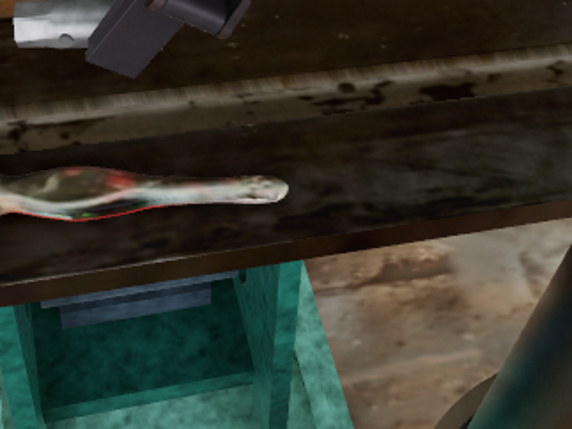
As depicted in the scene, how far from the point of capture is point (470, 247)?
1553 mm

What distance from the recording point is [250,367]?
131.2 cm

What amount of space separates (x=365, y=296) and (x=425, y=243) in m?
0.143

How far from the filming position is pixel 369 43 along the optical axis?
0.489 m

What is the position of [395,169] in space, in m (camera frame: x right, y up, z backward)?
(0.050, 0.020, -0.442)

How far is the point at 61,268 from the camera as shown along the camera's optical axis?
0.396m

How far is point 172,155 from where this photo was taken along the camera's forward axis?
435 millimetres

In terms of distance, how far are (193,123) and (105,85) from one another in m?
0.045

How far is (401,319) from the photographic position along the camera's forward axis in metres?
1.468

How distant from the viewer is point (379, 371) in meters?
1.416

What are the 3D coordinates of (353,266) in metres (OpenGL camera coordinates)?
(0.104, -0.080, -1.516)

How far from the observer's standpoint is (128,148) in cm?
43.5

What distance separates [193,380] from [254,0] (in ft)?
2.837

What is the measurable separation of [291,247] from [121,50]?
108 millimetres

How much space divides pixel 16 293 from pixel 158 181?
72 millimetres

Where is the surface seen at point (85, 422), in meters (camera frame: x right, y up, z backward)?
(-0.264, -0.274, -1.316)

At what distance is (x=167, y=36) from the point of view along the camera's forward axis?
39.2 centimetres

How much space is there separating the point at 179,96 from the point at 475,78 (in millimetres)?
149
